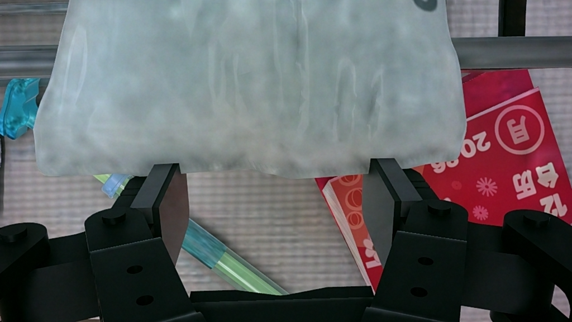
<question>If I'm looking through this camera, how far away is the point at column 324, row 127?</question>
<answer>14.4 cm</answer>
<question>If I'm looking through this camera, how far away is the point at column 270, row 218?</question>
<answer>52.2 cm</answer>
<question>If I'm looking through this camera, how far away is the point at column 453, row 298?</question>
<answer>7.7 cm</answer>
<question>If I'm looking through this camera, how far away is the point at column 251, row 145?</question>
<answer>14.4 cm</answer>
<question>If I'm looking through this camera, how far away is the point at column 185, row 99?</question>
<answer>14.0 cm</answer>
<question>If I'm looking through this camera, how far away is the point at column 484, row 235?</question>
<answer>11.4 cm</answer>
